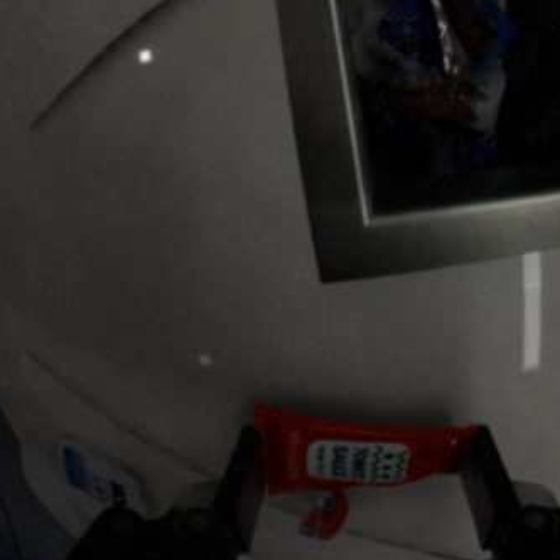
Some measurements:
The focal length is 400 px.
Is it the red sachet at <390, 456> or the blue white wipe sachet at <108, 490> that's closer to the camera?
red sachet
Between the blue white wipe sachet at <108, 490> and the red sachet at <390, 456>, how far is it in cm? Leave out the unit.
15.1
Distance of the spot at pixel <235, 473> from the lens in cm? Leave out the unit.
10.6
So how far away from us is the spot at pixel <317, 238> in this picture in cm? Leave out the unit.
11.6
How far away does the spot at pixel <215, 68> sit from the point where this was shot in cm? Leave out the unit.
10.6
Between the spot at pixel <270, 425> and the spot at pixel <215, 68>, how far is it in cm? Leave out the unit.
10.9
